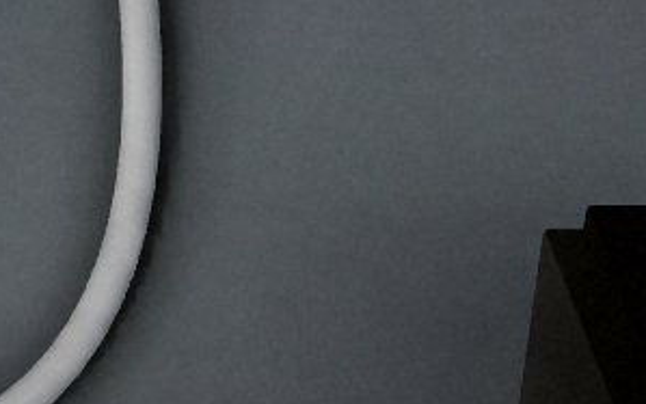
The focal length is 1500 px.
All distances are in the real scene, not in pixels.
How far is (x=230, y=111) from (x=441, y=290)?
52mm

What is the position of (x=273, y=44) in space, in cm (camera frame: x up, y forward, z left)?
(3.0, 29.1, 1.0)

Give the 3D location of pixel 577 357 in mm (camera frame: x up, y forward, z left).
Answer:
(-9, 90, -15)

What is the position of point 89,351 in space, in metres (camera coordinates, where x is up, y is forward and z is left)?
(-0.027, 0.265, 0.042)

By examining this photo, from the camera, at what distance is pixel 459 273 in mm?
282

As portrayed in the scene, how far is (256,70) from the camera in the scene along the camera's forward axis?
0.289m

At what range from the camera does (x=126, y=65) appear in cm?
27.6

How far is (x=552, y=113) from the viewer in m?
0.292

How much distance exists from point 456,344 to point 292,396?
3.2 centimetres

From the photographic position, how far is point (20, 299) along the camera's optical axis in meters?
0.272

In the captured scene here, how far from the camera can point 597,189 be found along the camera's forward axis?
28.9 cm

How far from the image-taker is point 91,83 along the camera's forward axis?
0.285m

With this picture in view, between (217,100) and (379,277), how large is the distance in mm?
46

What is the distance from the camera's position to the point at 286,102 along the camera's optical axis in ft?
0.945

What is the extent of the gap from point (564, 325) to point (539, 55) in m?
0.207

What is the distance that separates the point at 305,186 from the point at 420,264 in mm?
26

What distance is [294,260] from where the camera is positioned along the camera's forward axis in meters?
0.279
